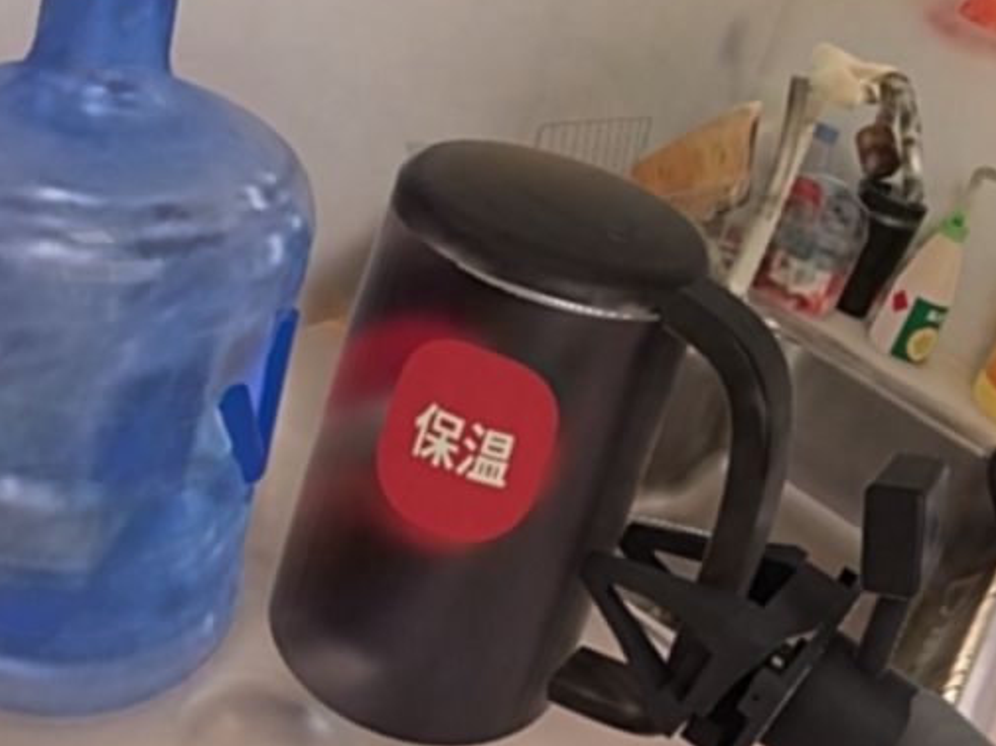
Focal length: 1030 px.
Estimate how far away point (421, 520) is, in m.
0.399
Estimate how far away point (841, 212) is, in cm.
102.8
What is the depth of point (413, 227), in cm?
37.0
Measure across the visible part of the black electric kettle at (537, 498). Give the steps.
Actual size ≈ 26.2 cm
Endpoints: (464, 745), (633, 182)
Apparent size = √((633 - 464)² + (745 - 182)²) = 588 px
